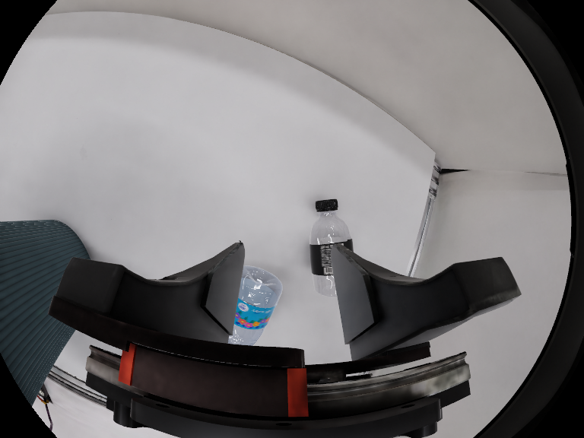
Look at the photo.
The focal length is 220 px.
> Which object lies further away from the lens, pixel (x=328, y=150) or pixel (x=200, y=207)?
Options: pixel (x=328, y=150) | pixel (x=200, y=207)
pixel (x=328, y=150)
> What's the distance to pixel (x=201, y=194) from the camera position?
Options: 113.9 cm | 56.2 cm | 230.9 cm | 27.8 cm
27.8 cm
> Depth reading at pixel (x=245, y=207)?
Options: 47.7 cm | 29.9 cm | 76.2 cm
29.9 cm
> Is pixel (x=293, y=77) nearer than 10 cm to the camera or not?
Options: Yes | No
No
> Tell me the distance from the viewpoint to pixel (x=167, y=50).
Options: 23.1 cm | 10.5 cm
23.1 cm
